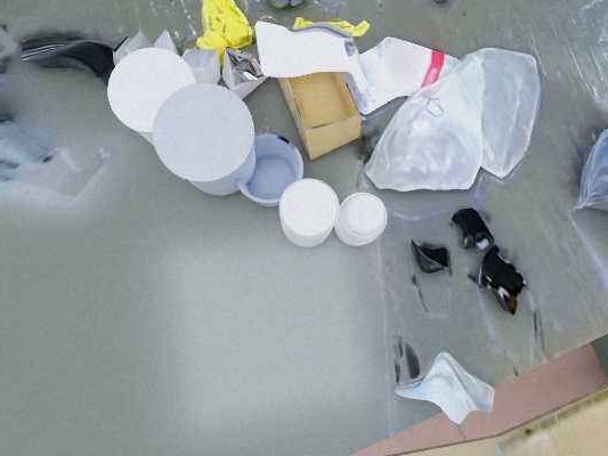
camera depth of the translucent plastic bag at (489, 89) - 45.5 inches
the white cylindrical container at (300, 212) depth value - 36.5 inches
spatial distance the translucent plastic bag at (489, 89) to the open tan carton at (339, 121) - 12.9 inches
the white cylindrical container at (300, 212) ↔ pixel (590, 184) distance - 21.5 inches
